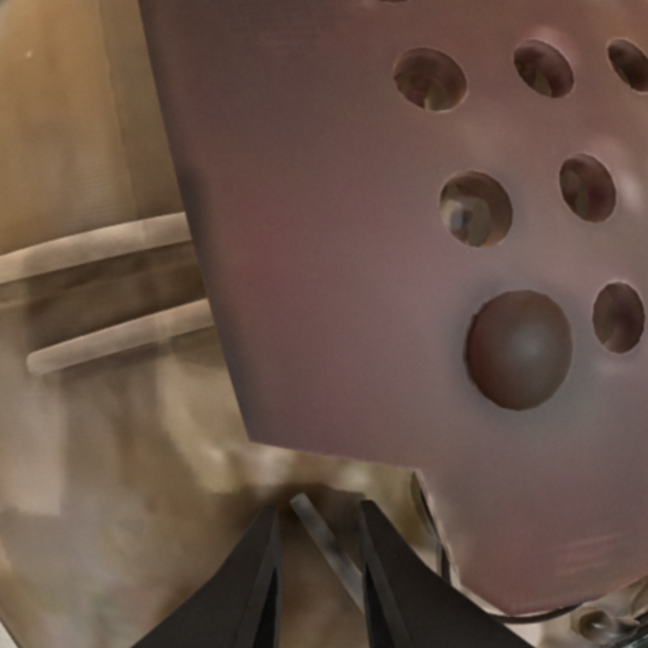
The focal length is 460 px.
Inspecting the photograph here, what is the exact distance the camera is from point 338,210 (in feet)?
0.132

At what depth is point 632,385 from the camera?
0.042m

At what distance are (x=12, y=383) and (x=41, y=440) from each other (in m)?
0.017

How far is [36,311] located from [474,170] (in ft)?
0.348

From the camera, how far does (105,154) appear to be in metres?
0.099

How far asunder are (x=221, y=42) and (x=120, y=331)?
0.239 feet

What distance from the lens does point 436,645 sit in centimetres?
4.7

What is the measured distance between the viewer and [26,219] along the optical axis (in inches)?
3.91

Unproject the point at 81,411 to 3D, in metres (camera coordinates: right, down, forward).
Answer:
(-0.061, 0.021, 0.103)

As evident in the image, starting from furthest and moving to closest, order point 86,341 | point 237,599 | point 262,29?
point 86,341 > point 237,599 > point 262,29

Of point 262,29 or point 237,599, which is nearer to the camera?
point 262,29

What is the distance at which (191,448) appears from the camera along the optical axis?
0.342 feet

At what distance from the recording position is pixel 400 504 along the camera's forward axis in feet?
0.349

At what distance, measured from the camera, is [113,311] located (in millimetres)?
102

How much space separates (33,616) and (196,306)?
118 millimetres

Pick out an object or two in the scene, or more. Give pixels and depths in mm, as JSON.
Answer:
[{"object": "wooden handle", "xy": [52, 361], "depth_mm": 96}, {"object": "thin grey tube", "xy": [306, 511], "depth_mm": 101}]

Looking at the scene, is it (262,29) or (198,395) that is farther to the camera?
(198,395)

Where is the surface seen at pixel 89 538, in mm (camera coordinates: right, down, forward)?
(-64, 58, 105)
